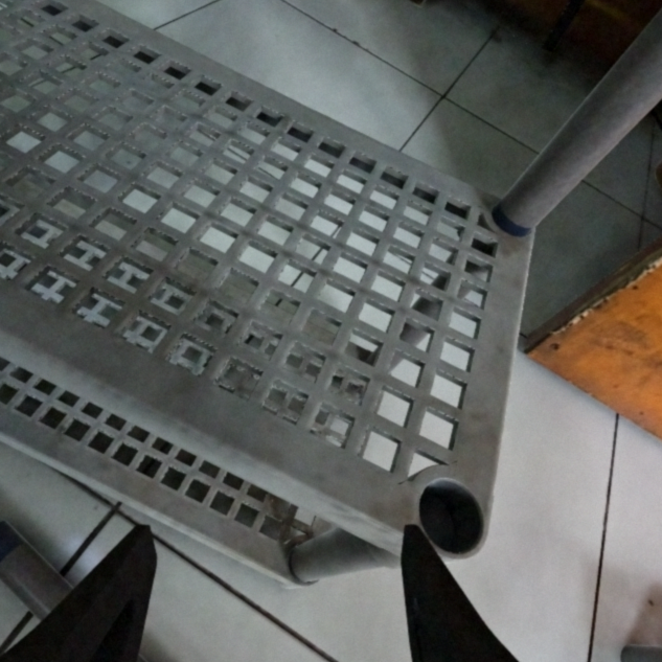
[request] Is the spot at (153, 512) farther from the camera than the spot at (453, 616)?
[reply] Yes.
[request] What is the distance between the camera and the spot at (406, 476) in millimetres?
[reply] About 178 millimeters.
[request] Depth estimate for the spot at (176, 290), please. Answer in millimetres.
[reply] About 424 millimeters.
